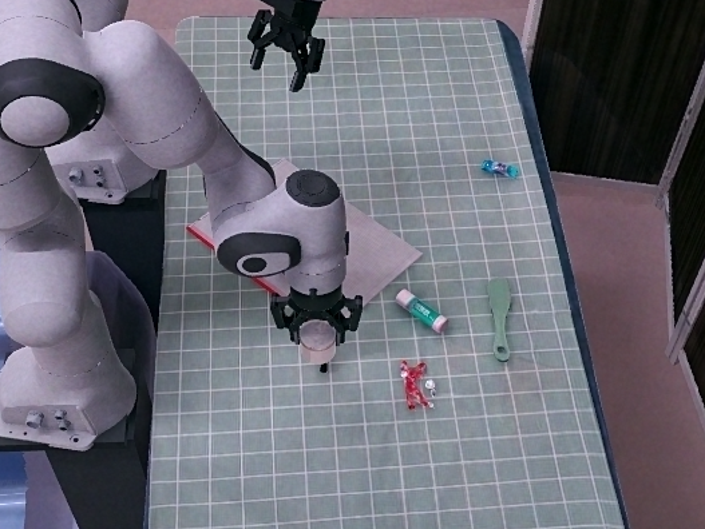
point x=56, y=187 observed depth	127 centimeters
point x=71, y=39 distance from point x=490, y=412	86 centimeters
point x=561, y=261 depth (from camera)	183 centimeters
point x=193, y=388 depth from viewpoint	165 centimeters
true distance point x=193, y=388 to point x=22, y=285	44 centimeters
